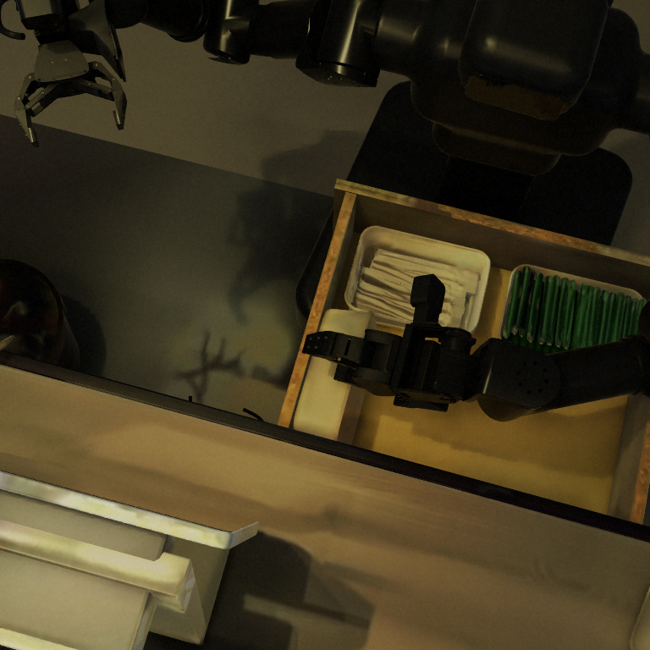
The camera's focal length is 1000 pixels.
- Please report the distance between the lens and the spot at pixel (395, 113).
[a] 11.8 feet
[b] 7.2 feet
- [b]
- What's the range from the camera to the spot at pixel (427, 348)?
[a] 15.1 feet
[b] 4.5 feet
[c] 27.4 feet
[d] 8.3 feet
- [b]
- distance from the spot at pixel (395, 113) to the spot at pixel (324, 382)?
[a] 4.3 feet
[b] 2.9 feet
- [b]
- Estimate, in the real 3D scene, the distance from the spot at pixel (448, 463) to the spot at pixel (314, 347).
[a] 2.4 feet
[b] 1.2 feet
[c] 0.6 feet
- [b]
- Is distance camera to the spot at pixel (575, 252) smaller than 2.3 feet?
[a] No
[b] Yes
- [a]
